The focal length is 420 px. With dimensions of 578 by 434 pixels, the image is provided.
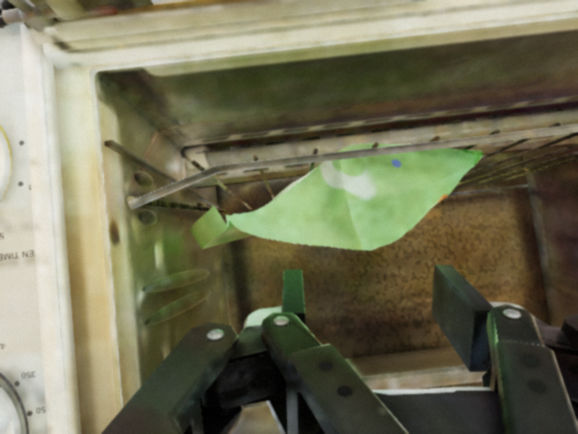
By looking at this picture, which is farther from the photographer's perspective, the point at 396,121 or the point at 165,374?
the point at 396,121

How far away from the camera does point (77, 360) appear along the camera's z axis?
0.122 meters

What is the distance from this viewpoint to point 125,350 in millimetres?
131

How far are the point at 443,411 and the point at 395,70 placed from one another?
0.388 feet

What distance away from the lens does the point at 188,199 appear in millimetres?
239

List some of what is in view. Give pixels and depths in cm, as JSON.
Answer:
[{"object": "oven rack", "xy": [143, 200], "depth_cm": 13.4}, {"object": "green snack pack", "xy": [345, 188], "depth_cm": 13.5}]

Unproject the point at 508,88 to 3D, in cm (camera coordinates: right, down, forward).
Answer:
(10.1, -5.9, 19.4)

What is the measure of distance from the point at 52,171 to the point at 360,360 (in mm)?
264

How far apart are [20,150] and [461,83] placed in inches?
6.55

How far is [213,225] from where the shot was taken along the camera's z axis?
15.6cm

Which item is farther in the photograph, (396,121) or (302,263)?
(302,263)

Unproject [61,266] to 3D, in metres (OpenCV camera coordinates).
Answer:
(-0.065, 0.014, 0.120)

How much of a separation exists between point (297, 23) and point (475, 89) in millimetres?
107

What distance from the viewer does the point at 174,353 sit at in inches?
4.20

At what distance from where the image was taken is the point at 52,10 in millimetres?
110

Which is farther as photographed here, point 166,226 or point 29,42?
point 166,226

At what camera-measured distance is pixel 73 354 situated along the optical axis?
0.121 m

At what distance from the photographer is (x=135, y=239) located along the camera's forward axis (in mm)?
151
